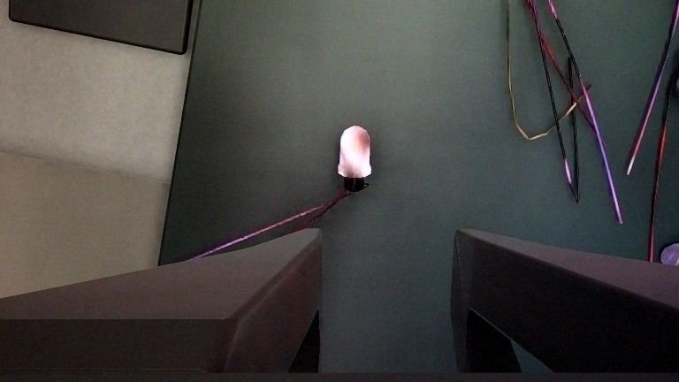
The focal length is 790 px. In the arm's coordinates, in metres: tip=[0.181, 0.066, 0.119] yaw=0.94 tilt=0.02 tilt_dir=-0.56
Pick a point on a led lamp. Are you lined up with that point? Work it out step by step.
Led lamp: at (358, 154)
Where the gripper would land: (373, 148)
Error right in the image ≈ -0.004 m
Error up in the image ≈ 0.002 m
Image right, in the arm's axes = (cos(yaw), sin(yaw)) = (cos(0.94), sin(0.94)) = (0.590, 0.808)
Image up, in the arm's axes = (-sin(yaw), cos(yaw)) = (-0.808, 0.590)
Move = error right × image right + error up × image up = -0.004 × (0.590, 0.808) + 0.002 × (-0.808, 0.590) = (-0.004, -0.002) m
Goal = tip + move = (0.181, 0.066) + (-0.004, -0.002) = (0.177, 0.064) m
Length of the move = √((-0.004)² + (-0.002)²) = 0.004 m
Lined up (within 0.02 m)? 0.004 < 0.02, so yes
